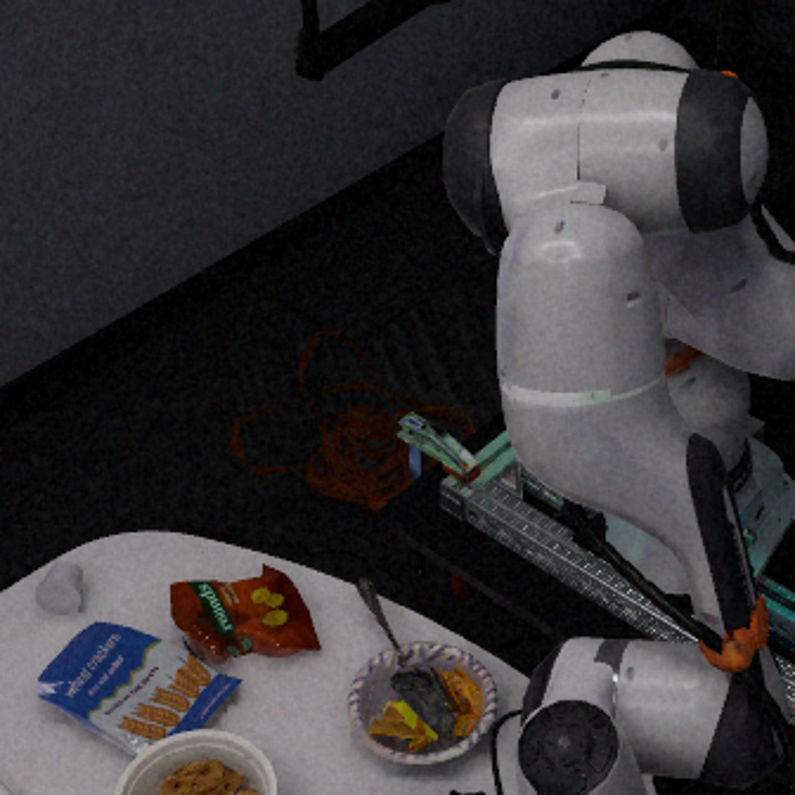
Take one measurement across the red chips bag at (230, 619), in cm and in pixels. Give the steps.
Real span ≈ 14.2 cm
Edges: (180, 630), (305, 604)
Span in pixels = sqrt((305 - 180)^2 + (630 - 604)^2) = 128 px
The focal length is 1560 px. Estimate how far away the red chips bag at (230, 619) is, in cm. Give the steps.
Distance from the camera = focal length * real span / span in pixels = 1560 * 14.2 / 128 = 173.1 cm
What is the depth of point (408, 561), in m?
2.766
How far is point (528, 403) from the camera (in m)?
1.001
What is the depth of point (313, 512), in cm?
285.9
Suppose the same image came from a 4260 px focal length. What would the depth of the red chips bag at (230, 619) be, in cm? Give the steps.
Distance from the camera = focal length * real span / span in pixels = 4260 * 14.2 / 128 = 472.6 cm
